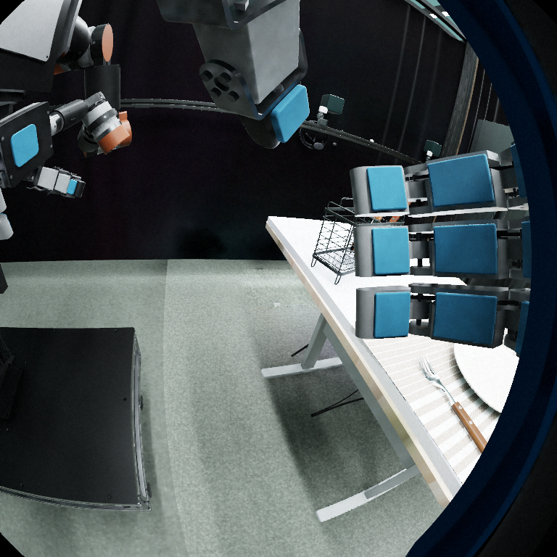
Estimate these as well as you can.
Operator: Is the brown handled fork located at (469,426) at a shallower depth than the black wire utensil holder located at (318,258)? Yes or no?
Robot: Yes
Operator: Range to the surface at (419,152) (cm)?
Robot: 157.4
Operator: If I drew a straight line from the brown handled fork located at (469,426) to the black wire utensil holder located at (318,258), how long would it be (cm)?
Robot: 39.2
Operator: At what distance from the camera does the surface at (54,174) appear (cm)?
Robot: 28.3
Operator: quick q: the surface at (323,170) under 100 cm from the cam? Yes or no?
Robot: No
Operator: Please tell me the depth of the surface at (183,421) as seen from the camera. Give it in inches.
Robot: 32.6
